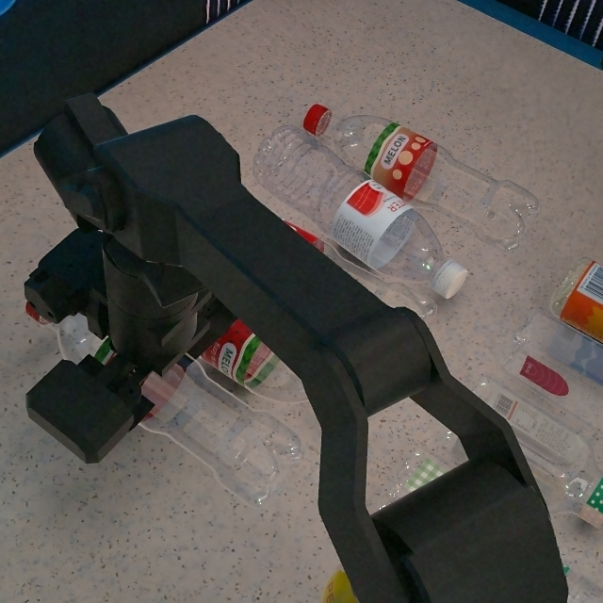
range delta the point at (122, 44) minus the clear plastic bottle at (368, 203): 156 millimetres
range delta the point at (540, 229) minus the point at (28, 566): 286 millimetres
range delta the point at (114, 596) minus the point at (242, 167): -304 millimetres
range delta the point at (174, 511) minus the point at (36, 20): -179 millimetres
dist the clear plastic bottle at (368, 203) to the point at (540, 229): 198 millimetres
